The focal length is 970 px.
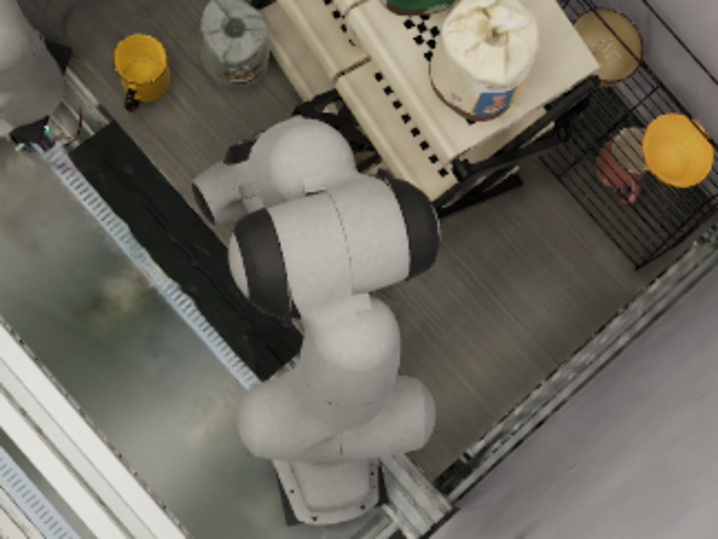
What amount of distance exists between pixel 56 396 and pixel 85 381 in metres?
1.015

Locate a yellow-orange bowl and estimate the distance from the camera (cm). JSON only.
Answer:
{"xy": [672, 164], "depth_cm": 159.6}

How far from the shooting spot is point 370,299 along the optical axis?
39.88 inches

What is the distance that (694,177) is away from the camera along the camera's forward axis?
5.135 ft

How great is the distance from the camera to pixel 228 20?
63.10 inches

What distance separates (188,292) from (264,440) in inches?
18.74

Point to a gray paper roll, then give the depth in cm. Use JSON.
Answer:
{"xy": [244, 32], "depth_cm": 160.0}

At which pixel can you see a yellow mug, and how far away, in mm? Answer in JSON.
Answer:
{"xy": [140, 56], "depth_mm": 1679}

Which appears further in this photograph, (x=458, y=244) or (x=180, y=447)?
(x=458, y=244)

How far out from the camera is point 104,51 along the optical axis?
168.7 centimetres

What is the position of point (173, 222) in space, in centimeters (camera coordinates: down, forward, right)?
(-7.6, 163.8, -30.6)

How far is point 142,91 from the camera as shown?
63.99 inches

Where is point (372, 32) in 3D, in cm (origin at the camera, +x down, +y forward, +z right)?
(-29.9, 126.7, 1.8)

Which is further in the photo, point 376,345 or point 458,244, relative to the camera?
point 458,244

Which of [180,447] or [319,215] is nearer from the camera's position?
[319,215]

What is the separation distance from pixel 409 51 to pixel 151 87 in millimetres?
526

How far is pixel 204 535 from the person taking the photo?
153.7cm

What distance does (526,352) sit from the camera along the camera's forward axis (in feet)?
5.428

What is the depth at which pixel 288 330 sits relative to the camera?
1620 mm

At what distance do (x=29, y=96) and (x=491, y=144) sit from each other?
0.723 m
